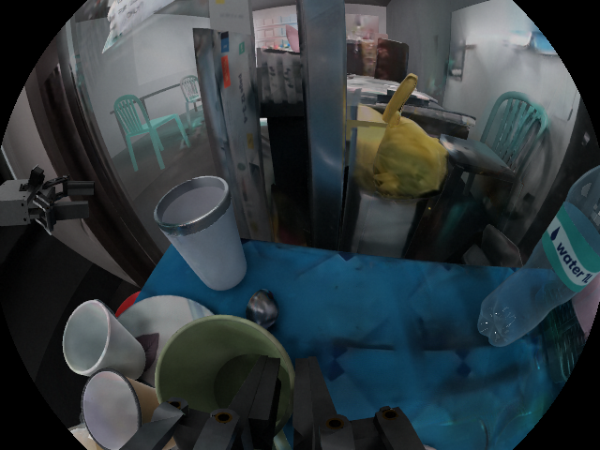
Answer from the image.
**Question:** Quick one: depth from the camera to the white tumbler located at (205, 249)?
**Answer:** 20.3cm, roughly.

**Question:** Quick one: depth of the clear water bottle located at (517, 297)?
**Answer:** 13.0cm, roughly.

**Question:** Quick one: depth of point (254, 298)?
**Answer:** 25.4cm, roughly.

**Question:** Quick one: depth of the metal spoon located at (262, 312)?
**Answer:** 24.5cm, roughly.

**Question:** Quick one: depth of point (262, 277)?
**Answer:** 28.5cm, roughly.

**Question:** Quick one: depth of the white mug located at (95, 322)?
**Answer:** 15.4cm, roughly.

